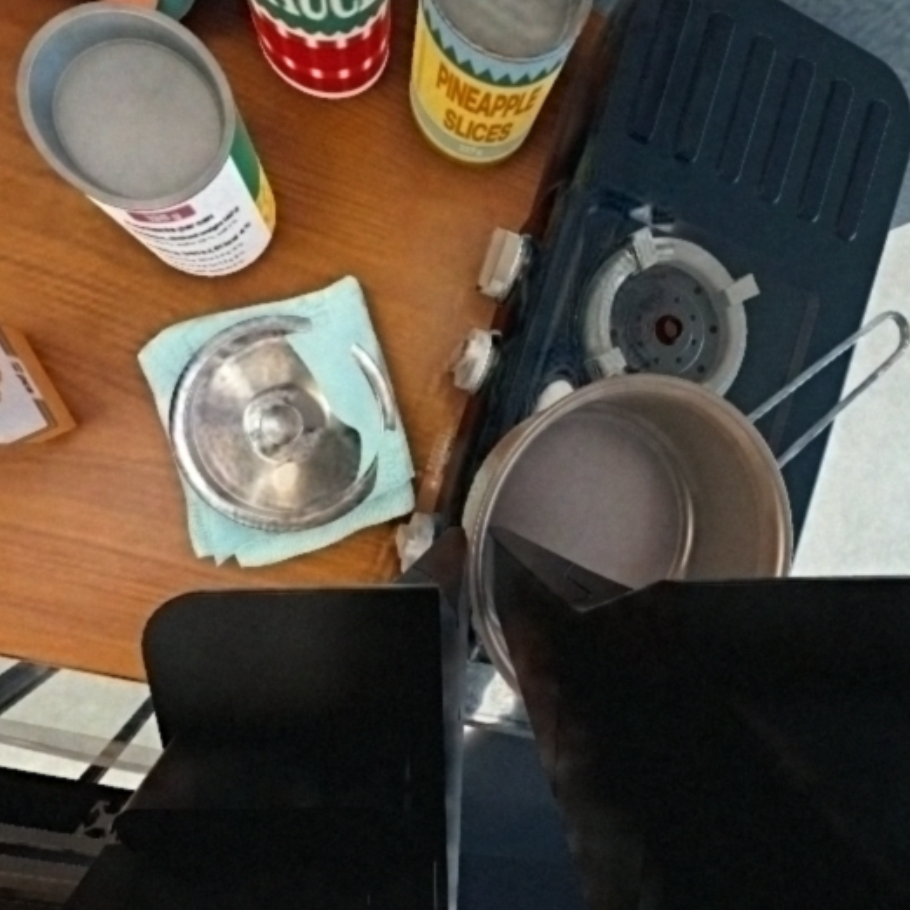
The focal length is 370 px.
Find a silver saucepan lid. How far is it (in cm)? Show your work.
Pixel: (243, 415)
Edges: (215, 335), (312, 527)
Size in the image = sqrt((312 - 215)^2 + (527 - 335)^2) = 215 px
Real size: about 9.8 cm
Distance from the camera = focal length * real size / size in the image = 370 * 9.8 / 215 = 16.9 cm
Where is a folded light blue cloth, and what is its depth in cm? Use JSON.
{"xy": [332, 361], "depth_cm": 17.0}
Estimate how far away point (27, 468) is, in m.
0.169
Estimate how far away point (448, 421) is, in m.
0.198
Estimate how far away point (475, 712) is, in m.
0.160
